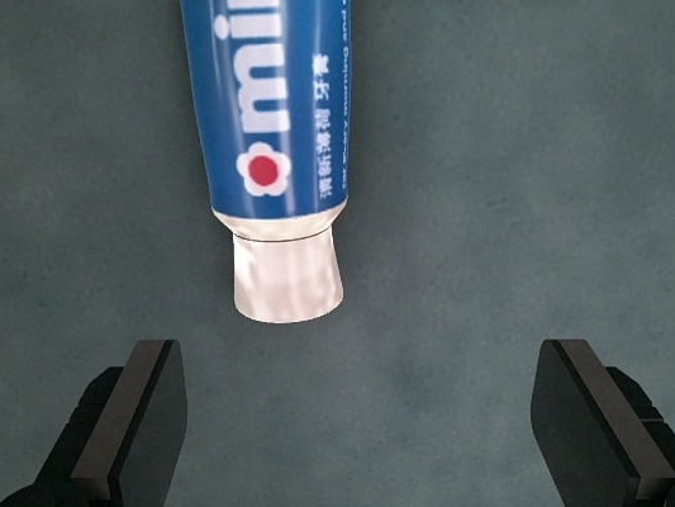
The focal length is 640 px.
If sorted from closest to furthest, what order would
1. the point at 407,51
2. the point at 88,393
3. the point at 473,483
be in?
the point at 88,393
the point at 407,51
the point at 473,483

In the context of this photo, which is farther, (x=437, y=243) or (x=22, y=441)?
(x=22, y=441)

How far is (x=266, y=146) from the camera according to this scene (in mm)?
153

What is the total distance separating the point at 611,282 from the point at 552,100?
0.215 feet

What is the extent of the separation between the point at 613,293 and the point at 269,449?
13.3 centimetres

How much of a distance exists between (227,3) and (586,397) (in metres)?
0.110

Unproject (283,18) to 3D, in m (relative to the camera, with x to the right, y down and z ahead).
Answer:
(-0.012, -0.053, 0.145)

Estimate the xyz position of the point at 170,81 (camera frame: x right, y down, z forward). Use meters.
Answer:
(-0.048, -0.049, 0.182)

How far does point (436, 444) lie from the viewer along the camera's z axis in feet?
0.783

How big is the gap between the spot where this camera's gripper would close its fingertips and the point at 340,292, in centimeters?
6.0

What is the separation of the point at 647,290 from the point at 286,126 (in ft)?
0.454

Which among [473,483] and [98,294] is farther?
[473,483]

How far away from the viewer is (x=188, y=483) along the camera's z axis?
24.2 cm

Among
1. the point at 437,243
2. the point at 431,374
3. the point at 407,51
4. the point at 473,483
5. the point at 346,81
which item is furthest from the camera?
the point at 473,483

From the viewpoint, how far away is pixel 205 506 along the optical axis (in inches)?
9.73

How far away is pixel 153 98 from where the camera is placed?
184 millimetres

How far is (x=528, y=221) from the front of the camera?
0.668 feet

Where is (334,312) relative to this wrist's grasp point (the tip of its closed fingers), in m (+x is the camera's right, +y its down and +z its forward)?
(-0.005, -0.004, 0.089)

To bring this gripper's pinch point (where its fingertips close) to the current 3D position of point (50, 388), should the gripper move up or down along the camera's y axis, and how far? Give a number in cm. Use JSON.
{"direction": "down", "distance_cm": 2.3}

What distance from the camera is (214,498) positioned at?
24.6 centimetres

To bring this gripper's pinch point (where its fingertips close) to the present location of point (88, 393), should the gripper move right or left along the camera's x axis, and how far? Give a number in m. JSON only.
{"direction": "left", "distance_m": 0.047}

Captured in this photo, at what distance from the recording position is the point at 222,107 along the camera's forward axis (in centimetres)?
15.2

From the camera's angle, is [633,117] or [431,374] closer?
[633,117]

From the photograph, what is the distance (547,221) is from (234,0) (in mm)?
118

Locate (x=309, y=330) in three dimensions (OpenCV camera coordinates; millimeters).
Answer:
(-9, 26, 217)

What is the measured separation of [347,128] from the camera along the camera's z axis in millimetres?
166

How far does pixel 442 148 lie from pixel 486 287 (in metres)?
0.050
